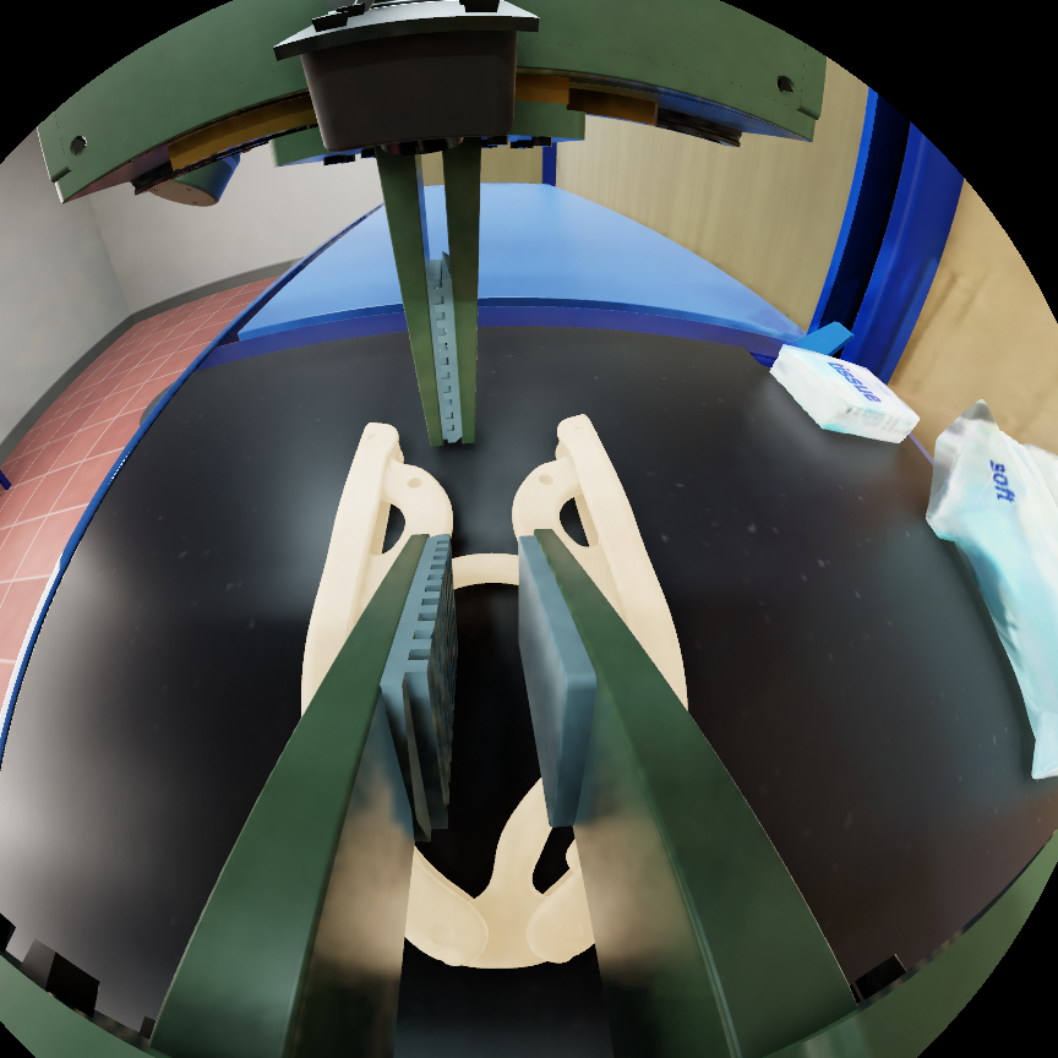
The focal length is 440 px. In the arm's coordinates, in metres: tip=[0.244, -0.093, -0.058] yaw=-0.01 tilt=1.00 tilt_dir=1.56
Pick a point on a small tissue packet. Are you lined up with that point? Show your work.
Small tissue packet: at (860, 413)
Going straight down, the gripper lands at: (485, 622)
Gap right in the picture ≈ 0.157 m
Gap up in the picture ≈ 0.078 m
Picture right, in the arm's axes = (cos(yaw), sin(yaw)) = (cos(-0.01), sin(-0.01)) = (1.000, -0.010)
Picture up, in the arm's axes = (-sin(yaw), cos(yaw)) = (0.010, 1.000)
Move = gap right × picture right + gap up × picture up = 0.157 × (1.000, -0.010) + 0.078 × (0.010, 1.000) = (0.158, 0.076) m
Target = tip + move = (0.244, -0.093) + (0.158, 0.076) = (0.402, -0.017) m
Length of the move = √(0.158² + 0.076²) = 0.175 m
Lined up (within 0.02 m)? 0.175 ≥ 0.02, so no
